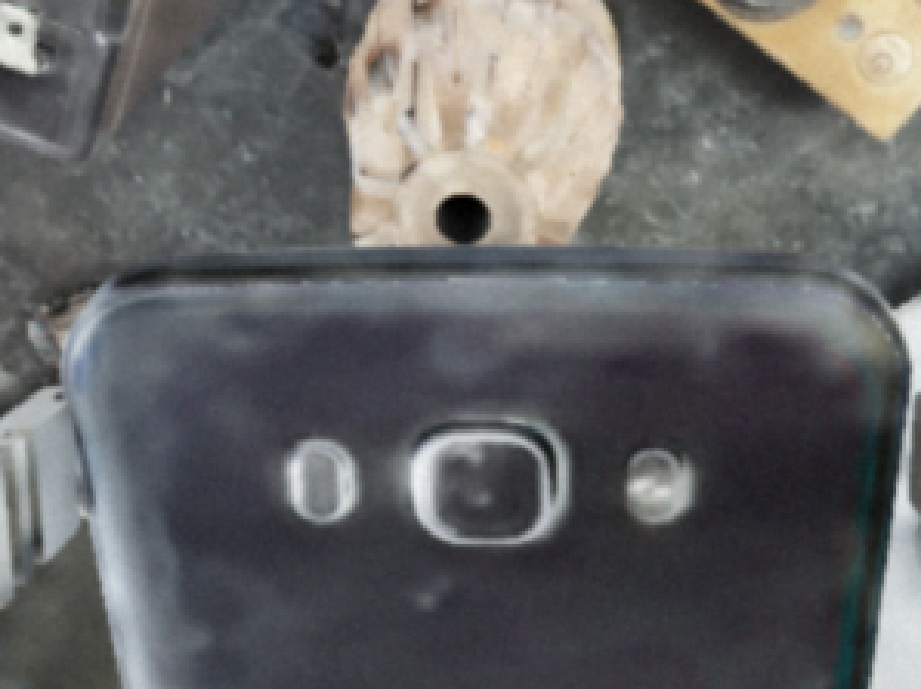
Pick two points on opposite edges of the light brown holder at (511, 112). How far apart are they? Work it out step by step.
Real size ~ 5.1 cm
Opposite edges: (346, 93), (620, 87)
Size in pixels = sqrt((620 - 346)**2 + (93 - 87)**2) = 274 px
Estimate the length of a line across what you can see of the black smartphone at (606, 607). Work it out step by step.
Real size ~ 7.4 cm
Opposite edges: (108, 607), (880, 607)
Size in pixels = 880 - 108 = 772 px
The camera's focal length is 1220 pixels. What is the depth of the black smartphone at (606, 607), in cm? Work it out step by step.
Depth = focal length * real size / size in pixels = 1220 * 7.4 / 772 = 11.7 cm
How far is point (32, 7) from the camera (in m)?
0.159
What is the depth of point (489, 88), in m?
0.189
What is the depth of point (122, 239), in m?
0.281
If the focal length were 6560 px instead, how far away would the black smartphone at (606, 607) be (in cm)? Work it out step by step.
Depth = focal length * real size / size in pixels = 6560 * 7.4 / 772 = 62.9 cm
